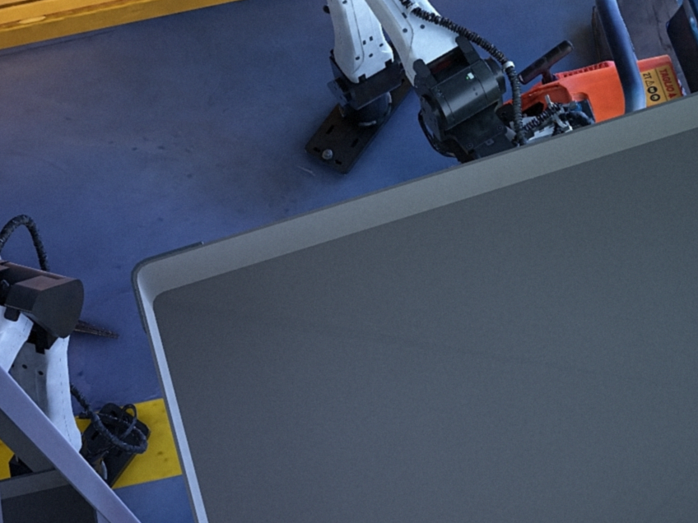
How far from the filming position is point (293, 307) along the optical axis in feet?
3.182

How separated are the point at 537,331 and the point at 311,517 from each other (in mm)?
191

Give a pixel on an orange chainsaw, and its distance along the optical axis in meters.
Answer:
(621,50), 1.616 meters

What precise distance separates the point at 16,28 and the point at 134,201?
277 mm

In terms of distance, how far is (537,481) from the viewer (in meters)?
0.905

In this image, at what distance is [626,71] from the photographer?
63.18 inches

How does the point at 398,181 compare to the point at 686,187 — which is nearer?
the point at 686,187

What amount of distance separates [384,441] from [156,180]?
3.523 feet

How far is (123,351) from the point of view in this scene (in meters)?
1.838

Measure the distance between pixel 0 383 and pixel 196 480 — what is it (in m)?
0.182

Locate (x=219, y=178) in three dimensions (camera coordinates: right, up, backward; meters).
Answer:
(-0.175, 0.111, -1.929)

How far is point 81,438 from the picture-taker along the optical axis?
163.7 cm

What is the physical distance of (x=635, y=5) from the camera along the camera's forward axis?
6.332ft

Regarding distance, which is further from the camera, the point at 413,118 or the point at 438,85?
the point at 413,118

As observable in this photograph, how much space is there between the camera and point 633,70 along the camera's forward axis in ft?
5.263

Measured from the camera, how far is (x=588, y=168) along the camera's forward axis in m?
0.992

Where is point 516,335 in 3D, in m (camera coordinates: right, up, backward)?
(0.111, -0.049, -0.947)

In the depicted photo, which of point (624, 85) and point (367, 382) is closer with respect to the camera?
point (367, 382)
